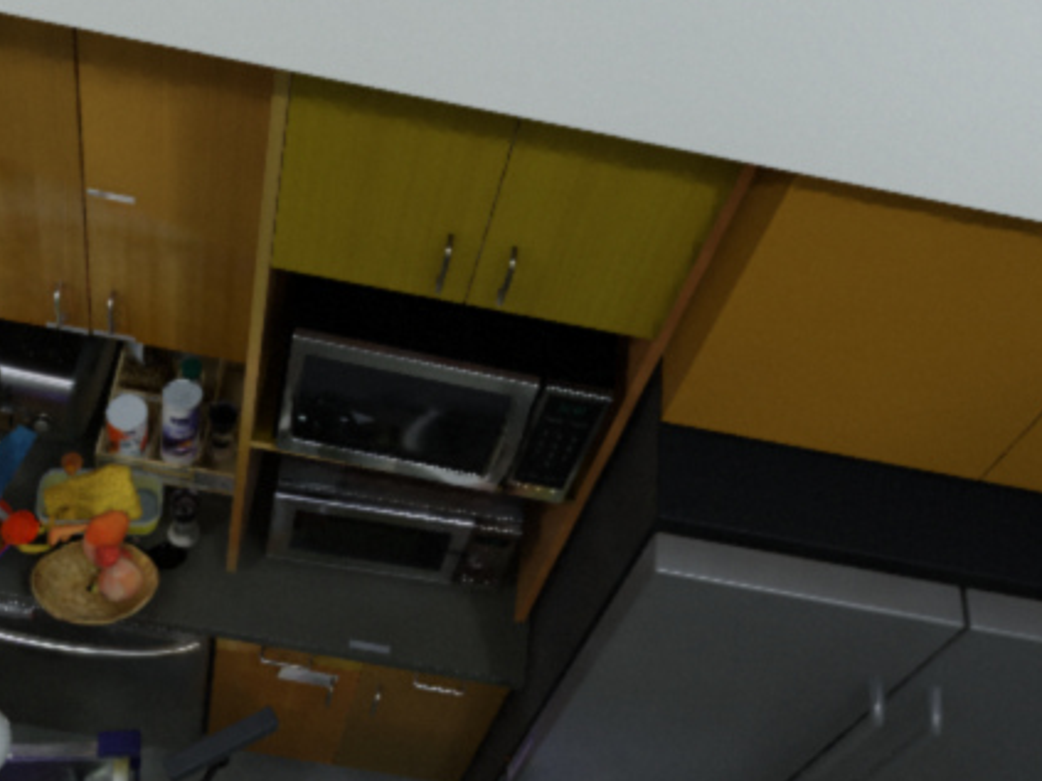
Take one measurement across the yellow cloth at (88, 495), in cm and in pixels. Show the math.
Real size: about 17.7 cm
Edges: (44, 499), (137, 491)
Size in pixels = sqrt((137 - 44)^2 + (499 - 491)^2) = 93 px
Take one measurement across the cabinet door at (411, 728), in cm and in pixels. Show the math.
Real size: about 30.0 cm
Edges: (347, 718), (482, 741)
Size in pixels = sqrt((482 - 347)^2 + (741 - 718)^2) = 137 px
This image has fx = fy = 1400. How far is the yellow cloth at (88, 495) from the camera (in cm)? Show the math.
Distance = focal length * real size / size in pixels = 1400 * 17.7 / 93 = 266.5 cm
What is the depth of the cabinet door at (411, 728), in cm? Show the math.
Distance = focal length * real size / size in pixels = 1400 * 30.0 / 137 = 306.6 cm
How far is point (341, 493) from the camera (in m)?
2.602
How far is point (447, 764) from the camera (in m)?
3.203
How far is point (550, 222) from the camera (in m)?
1.847
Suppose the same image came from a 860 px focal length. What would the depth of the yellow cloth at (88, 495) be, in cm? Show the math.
Distance = focal length * real size / size in pixels = 860 * 17.7 / 93 = 163.7 cm
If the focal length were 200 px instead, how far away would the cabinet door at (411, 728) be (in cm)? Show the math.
Distance = focal length * real size / size in pixels = 200 * 30.0 / 137 = 43.8 cm
